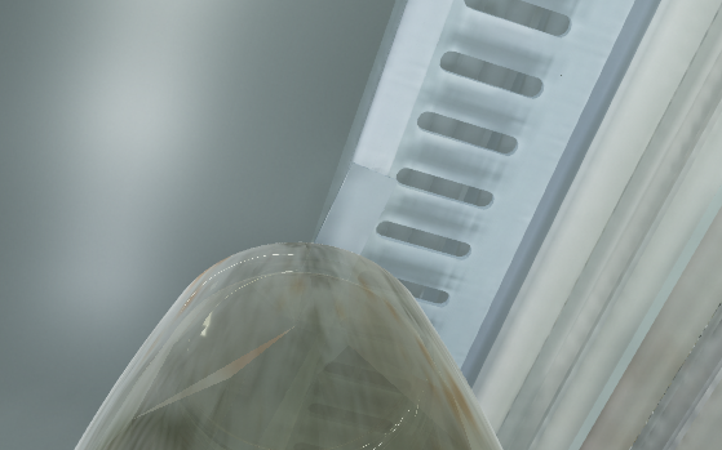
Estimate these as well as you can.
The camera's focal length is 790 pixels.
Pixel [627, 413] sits 0.172 meters from the camera.
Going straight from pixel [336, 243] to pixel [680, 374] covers 0.088 meters.
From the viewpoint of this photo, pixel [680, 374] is 0.180 meters away.
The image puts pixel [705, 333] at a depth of 0.175 meters.
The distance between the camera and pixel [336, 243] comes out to 0.146 meters.
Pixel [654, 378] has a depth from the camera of 0.168 meters.
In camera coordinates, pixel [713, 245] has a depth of 0.155 meters.
